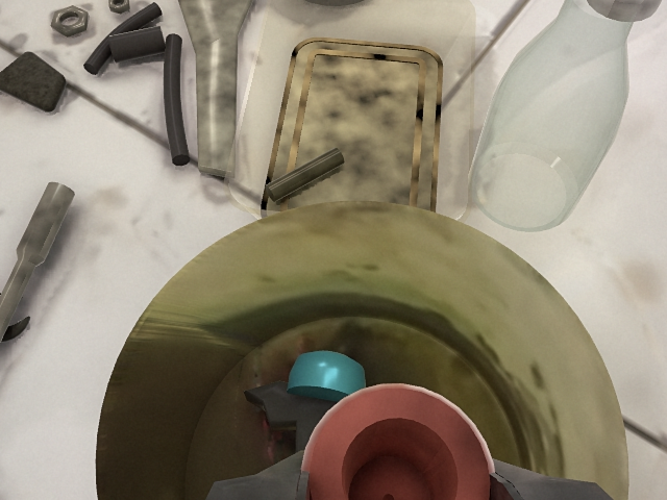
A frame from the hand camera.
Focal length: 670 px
- which one closer to camera, the dark flat block at x=29, y=78 or the clear glass bottle at x=554, y=152?
- The clear glass bottle.
- Which lies at a shorter distance from the camera: pixel x=372, y=78 or pixel x=269, y=443?
- Pixel x=269, y=443.
- Determine whether the dark grey rod at x=275, y=186 is positioned at a distance of less than 50 centimeters from the camera. Return a boolean.
- True
- From this vantage point, how far off is pixel x=372, y=124? Give it in centimeters.
- Approx. 37.8 centimeters.
